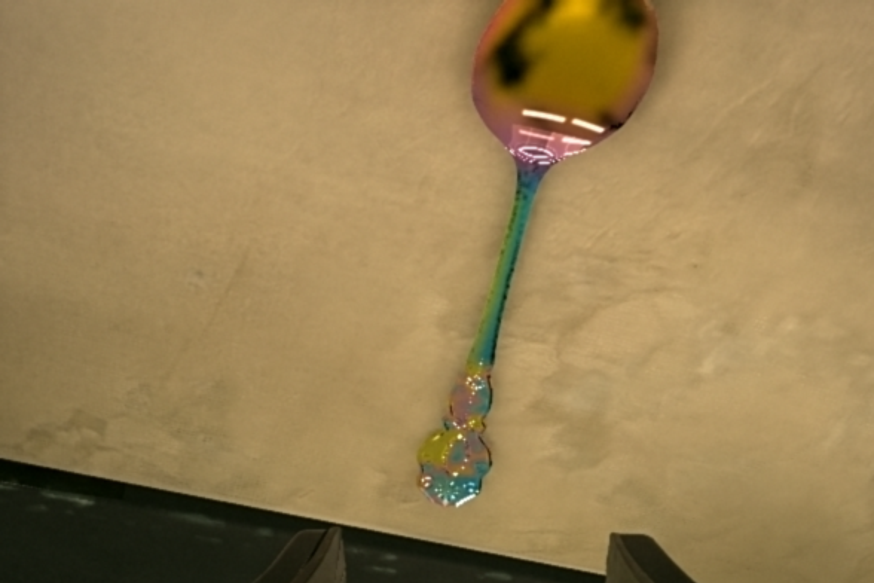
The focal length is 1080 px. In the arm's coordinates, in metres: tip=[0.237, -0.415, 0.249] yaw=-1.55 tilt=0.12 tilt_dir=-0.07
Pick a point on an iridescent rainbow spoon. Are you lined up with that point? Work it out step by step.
Iridescent rainbow spoon: at (583, 94)
Where the gripper would land: (476, 15)
Error right in the picture ≈ 0.028 m
Error up in the picture ≈ -0.019 m
Picture right, in the arm's axes = (cos(yaw), sin(yaw)) = (cos(-1.55), sin(-1.55)) = (0.021, -1.000)
Picture up, in the arm's axes = (-sin(yaw), cos(yaw)) = (1.000, 0.021)
Move = error right × picture right + error up × picture up = 0.028 × (0.021, -1.000) + (-0.019) × (1.000, 0.021) = (-0.018, -0.028) m
Goal = tip + move = (0.237, -0.415) + (-0.018, -0.028) = (0.219, -0.443) m
Length of the move = √((-0.018)² + (-0.028)²) = 0.033 m
Lined up (within 0.02 m)? 0.033 ≥ 0.02, so no
